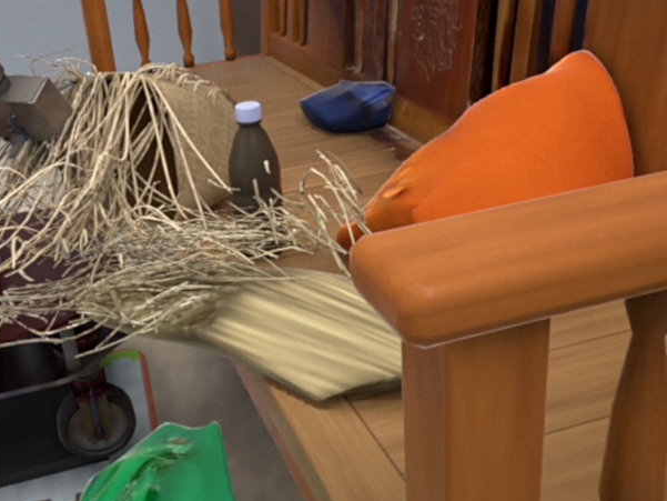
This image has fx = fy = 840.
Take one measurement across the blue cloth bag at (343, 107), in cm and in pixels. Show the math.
Real size ≈ 19.1 cm
Edge pixels: (299, 107), (391, 107)
Size in the image = 391 - 299 = 92 px
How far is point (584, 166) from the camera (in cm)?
93.6
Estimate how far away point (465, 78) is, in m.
1.349
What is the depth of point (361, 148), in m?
1.526
